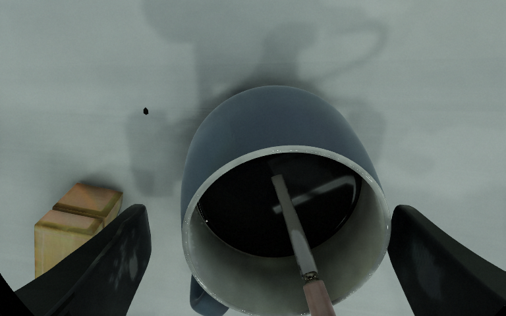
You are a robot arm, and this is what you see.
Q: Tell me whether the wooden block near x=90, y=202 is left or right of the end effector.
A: left
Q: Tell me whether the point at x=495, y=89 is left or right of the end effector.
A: right
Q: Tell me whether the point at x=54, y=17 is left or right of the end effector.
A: left
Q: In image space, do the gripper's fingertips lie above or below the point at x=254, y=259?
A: above
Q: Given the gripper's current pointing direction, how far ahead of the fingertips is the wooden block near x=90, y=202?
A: 0.051m
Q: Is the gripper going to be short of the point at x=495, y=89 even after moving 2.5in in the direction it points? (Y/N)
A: Y
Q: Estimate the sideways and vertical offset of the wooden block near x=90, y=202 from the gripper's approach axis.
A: left by 0.102m, down by 0.026m
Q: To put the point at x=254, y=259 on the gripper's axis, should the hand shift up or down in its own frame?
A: down
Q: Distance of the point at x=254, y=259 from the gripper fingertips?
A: 0.047m
